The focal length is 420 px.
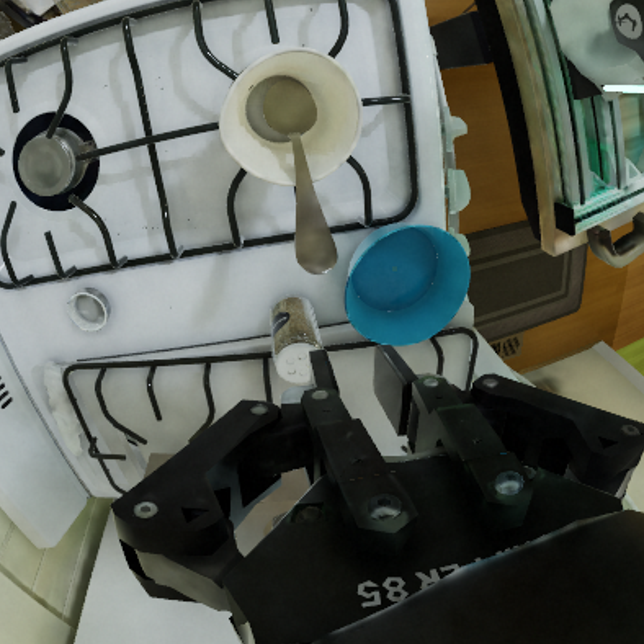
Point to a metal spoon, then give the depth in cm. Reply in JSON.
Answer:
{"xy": [309, 244], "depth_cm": 22.3}

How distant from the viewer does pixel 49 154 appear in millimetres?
302

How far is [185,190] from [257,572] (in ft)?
1.185

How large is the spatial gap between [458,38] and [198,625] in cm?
90.4

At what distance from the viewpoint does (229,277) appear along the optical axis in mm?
386

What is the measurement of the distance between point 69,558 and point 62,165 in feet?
1.968

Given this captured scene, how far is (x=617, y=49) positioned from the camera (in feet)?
0.915

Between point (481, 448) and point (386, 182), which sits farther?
point (386, 182)

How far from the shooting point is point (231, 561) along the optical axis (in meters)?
0.072

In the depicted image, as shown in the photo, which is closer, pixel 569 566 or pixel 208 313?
pixel 569 566

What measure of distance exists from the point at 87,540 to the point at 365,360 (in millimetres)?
587

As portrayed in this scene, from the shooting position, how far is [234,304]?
1.316 feet

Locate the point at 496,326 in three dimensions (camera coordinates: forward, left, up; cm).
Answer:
(166.3, -73.7, -3.3)

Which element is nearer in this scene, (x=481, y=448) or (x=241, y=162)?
(x=481, y=448)

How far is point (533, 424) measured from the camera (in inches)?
4.33

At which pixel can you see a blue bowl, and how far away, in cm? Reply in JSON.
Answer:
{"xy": [398, 255], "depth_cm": 39.8}

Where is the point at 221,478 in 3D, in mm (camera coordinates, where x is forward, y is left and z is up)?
(94, 23, -38)

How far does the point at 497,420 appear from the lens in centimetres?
12.1

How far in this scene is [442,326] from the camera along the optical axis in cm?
39.4
